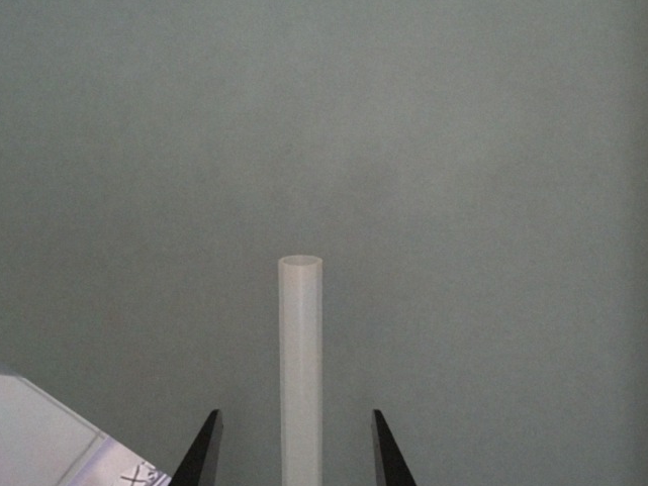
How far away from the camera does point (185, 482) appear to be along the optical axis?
0.081 meters

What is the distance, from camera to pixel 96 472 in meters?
0.755

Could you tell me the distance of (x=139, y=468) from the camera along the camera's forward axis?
2.405 ft

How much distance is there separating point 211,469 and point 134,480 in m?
0.793

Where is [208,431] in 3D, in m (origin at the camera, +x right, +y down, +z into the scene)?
(-0.025, 0.040, 0.093)

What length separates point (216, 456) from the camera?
3.81 inches

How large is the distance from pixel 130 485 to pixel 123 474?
0.022 m

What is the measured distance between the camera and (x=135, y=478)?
2.414ft

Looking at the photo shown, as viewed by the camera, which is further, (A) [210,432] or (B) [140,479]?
(B) [140,479]

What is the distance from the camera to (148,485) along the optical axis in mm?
731

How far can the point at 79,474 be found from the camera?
0.773 meters

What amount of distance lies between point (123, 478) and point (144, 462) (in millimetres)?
52

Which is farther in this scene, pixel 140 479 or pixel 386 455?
pixel 140 479

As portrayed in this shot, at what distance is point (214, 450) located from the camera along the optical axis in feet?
0.311

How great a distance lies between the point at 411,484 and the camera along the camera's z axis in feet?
0.267

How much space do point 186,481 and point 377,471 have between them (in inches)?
1.55

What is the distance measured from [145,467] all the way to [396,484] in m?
0.795

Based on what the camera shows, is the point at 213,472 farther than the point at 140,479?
No

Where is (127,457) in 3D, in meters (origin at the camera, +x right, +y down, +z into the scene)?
(-0.334, 0.364, 0.736)

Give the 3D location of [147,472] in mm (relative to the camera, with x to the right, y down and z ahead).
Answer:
(-298, 385, 730)

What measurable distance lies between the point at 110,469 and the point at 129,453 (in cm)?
5.2
